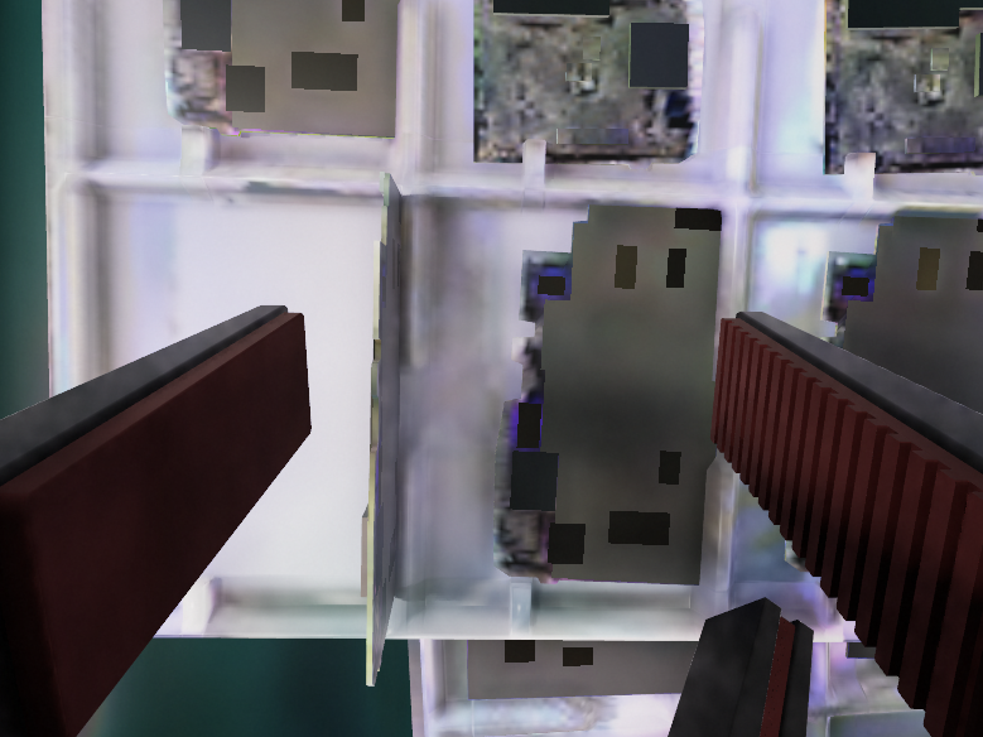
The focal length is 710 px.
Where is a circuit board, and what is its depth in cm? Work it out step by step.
Position in the image: (375, 528)
Edge pixels: (374, 686), (389, 172)
Span in the image = √((389 - 374)² + (686 - 172)²) = 514 px
Real span ≈ 9.6 cm
Distance from the camera = focal length × real span / span in the image = 710 × 9.6 / 514 = 13.3 cm
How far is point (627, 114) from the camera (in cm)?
17.0
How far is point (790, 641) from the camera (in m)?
0.157
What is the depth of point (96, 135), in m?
0.166
